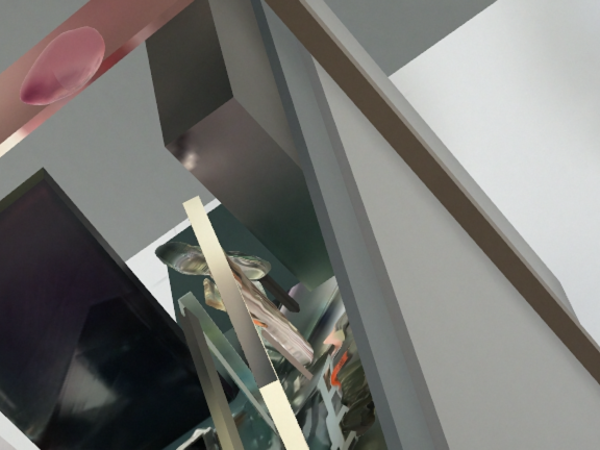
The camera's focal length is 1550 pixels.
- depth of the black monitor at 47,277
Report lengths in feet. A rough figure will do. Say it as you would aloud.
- Ten feet.
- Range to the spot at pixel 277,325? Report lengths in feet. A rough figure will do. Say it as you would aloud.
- Ten feet.
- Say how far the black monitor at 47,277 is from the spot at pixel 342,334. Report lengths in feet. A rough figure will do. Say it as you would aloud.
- Two feet.
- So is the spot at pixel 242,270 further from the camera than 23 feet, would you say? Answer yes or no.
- No.
